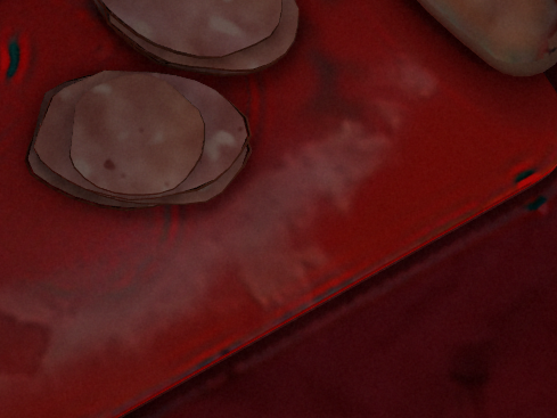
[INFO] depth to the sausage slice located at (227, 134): 521 mm
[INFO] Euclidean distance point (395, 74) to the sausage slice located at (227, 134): 60 mm
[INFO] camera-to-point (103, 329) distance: 512 mm
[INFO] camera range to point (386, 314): 530 mm
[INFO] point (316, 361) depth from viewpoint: 525 mm
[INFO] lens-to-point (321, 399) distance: 522 mm
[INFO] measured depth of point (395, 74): 539 mm
